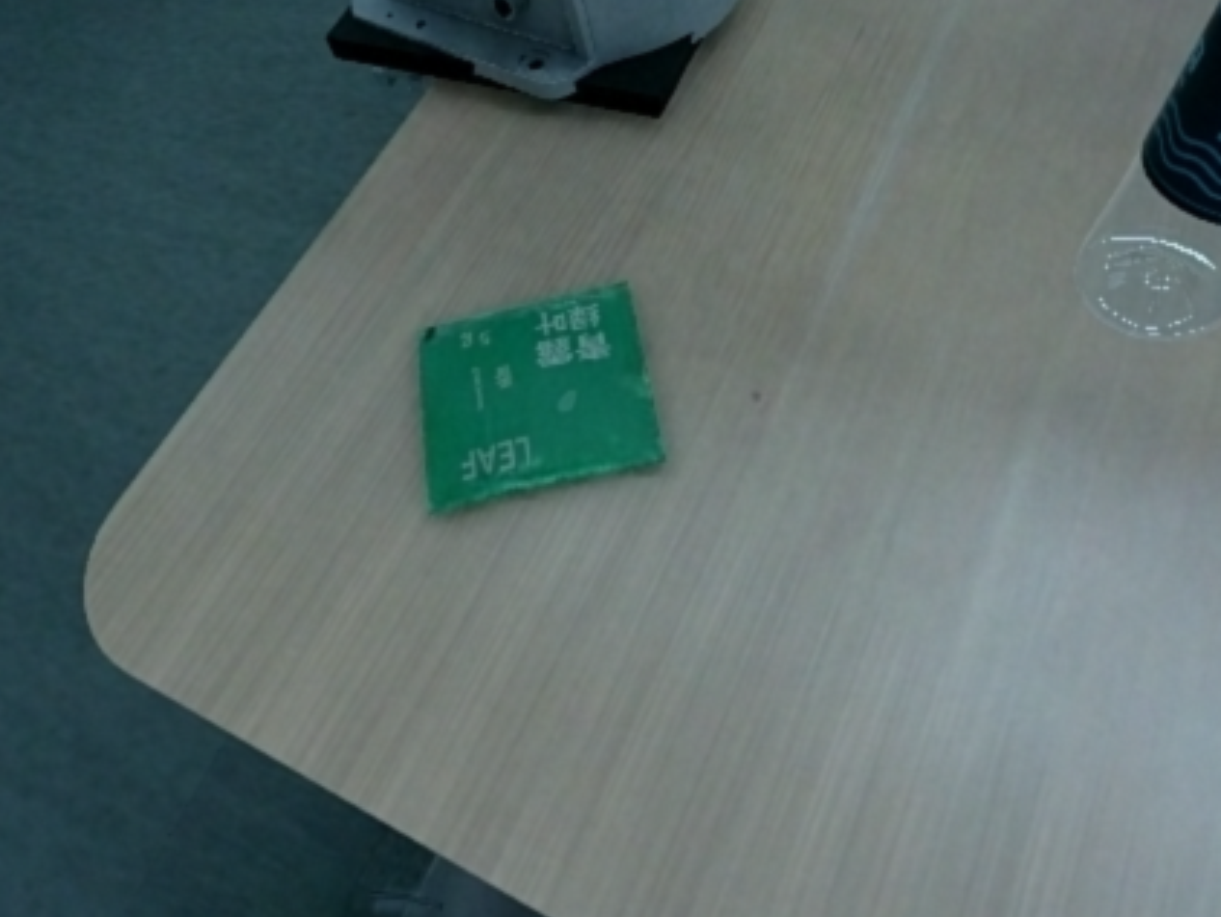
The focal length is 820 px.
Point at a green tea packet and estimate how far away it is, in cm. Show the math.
Pixel: (525, 423)
Endpoints: (422, 421), (647, 370)
Span in pixels = sqrt((647 - 422)^2 + (421 - 370)^2) = 231 px
True span ≈ 9.9 cm
Depth = focal length * true span / span in pixels = 820 * 9.9 / 231 = 35.1 cm
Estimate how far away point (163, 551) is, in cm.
34.9
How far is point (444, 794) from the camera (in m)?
0.289
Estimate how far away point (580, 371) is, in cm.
34.9
